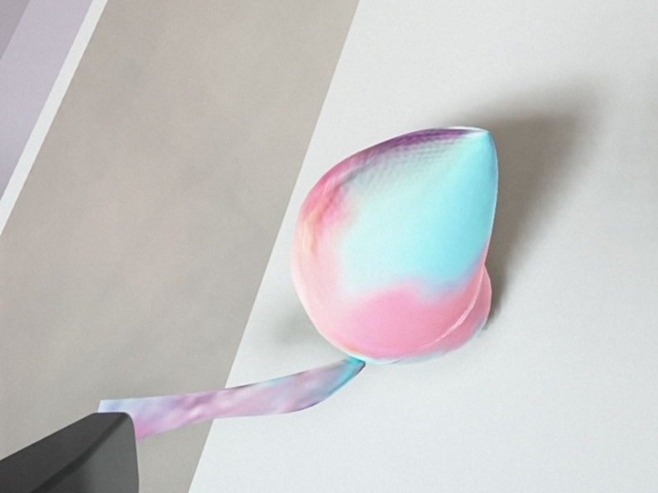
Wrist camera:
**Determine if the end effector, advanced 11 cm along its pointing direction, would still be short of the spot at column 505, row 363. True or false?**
true

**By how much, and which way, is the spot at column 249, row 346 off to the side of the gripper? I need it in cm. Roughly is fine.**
left by 8 cm

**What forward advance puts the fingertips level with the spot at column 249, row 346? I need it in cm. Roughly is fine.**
29 cm

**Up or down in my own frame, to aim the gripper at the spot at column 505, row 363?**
down

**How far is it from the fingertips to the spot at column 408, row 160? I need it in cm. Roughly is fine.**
20 cm

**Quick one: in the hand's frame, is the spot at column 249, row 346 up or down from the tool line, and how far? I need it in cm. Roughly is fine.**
down by 12 cm

